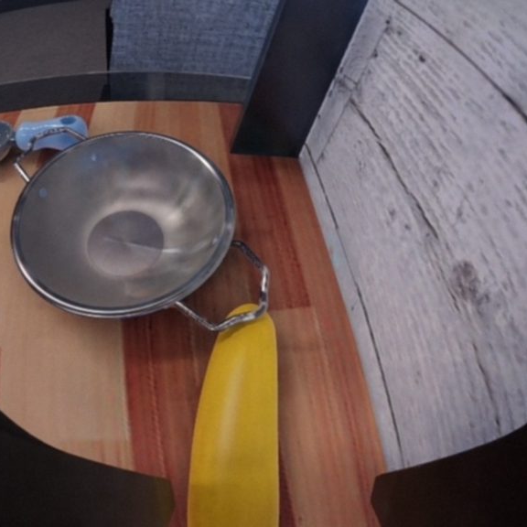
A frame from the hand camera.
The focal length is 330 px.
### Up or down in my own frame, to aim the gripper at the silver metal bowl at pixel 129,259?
Move up.

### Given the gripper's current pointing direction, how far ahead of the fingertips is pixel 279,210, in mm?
Still 103 mm.

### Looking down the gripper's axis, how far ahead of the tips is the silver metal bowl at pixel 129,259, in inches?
Estimated 2.6 in.

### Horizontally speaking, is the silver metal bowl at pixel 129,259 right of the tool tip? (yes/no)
No.

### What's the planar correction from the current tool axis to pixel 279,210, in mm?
The gripper should go 7 mm to the right and 95 mm up.

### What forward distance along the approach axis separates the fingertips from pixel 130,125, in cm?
Close to 11.5 cm.

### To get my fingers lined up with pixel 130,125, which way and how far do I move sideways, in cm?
Close to 8.8 cm to the left.

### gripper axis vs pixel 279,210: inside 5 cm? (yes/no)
No.

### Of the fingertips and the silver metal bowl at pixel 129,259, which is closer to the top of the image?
The silver metal bowl at pixel 129,259 is nearer the top of the image than the fingertips.

